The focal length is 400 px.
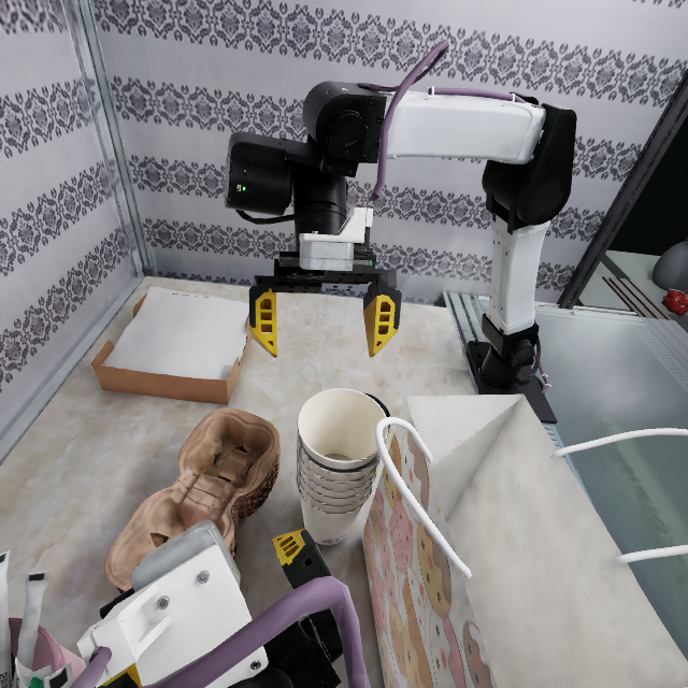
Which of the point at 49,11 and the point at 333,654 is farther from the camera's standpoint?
the point at 49,11

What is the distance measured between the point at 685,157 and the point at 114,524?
215.1 cm

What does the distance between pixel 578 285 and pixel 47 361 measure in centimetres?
111.9

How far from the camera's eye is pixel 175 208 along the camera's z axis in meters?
0.872

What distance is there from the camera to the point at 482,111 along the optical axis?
39.7 centimetres

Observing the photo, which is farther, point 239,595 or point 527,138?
point 527,138

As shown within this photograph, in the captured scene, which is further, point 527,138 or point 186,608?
point 527,138

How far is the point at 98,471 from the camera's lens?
53.6 centimetres

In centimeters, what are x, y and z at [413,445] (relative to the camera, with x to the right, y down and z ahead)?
(5.5, 8.1, 31.7)

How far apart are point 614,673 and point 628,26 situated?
889 mm

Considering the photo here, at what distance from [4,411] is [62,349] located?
0.148m

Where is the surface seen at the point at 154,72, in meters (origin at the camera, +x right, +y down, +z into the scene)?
(-0.340, -0.486, 0.710)

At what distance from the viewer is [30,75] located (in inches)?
22.73

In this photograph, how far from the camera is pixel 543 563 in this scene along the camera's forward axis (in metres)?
0.327

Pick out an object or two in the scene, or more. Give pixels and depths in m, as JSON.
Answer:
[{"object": "wrapped straw", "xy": [36, 585], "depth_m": 0.269}, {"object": "paper coffee cup", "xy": [349, 436], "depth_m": 0.450}, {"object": "white paper bag", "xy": [478, 515], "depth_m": 0.430}, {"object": "brown napkin holder", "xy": [161, 382], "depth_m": 0.615}, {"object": "stacked paper cup", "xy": [339, 510], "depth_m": 0.415}]

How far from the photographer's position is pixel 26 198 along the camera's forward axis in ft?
1.943

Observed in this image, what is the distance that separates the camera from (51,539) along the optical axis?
1.531ft

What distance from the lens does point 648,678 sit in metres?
0.234
